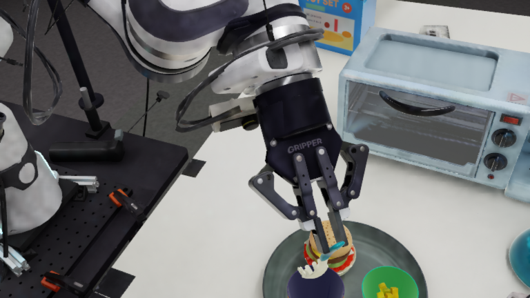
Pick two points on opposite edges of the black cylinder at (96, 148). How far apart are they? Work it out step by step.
Physical size ≈ 16.8 cm
Edges: (49, 157), (124, 144)
Apparent size = √((124 − 49)² + (157 − 144)²) = 76 px
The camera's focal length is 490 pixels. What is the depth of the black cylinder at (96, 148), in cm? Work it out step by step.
Distance = focal length × physical size ÷ apparent size = 490 × 16.8 ÷ 76 = 108.3 cm
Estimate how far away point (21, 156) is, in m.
0.859
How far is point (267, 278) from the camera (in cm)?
78.0
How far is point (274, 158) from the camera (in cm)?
50.1
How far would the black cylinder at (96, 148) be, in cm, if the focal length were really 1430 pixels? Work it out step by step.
Distance = focal length × physical size ÷ apparent size = 1430 × 16.8 ÷ 76 = 316.1 cm
